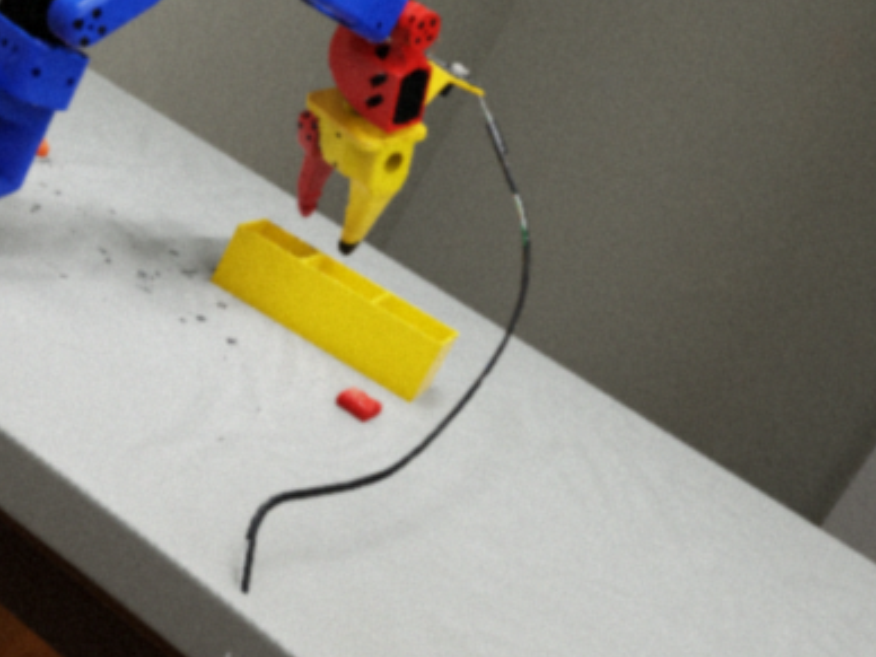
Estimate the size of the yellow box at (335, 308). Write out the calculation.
Real size ≈ 14.6 cm
Opposite edges: (228, 244), (437, 370)
Apparent size = √((437 − 228)² + (370 − 244)²) = 244 px
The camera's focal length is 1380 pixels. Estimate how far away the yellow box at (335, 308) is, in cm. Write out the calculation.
Distance = focal length × real size ÷ apparent size = 1380 × 14.6 ÷ 244 = 82.6 cm
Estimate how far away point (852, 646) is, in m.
0.786
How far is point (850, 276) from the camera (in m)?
2.589
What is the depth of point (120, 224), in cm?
86.2
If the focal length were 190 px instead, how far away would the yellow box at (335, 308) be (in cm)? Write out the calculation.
Distance = focal length × real size ÷ apparent size = 190 × 14.6 ÷ 244 = 11.4 cm
